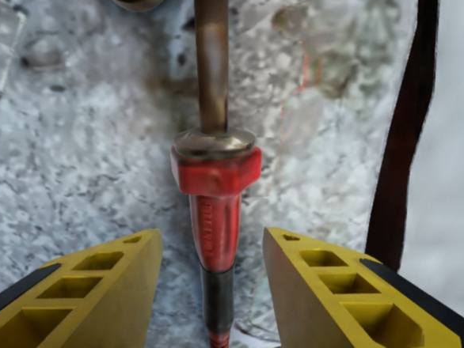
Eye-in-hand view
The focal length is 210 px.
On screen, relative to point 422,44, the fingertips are lower.
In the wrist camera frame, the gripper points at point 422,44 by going up.
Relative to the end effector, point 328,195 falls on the right.
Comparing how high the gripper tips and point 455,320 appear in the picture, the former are higher.
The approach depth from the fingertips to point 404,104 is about 87mm.
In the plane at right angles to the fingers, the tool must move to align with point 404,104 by 141mm right and 42mm up.
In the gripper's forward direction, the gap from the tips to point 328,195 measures 11mm.
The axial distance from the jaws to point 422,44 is 56mm.
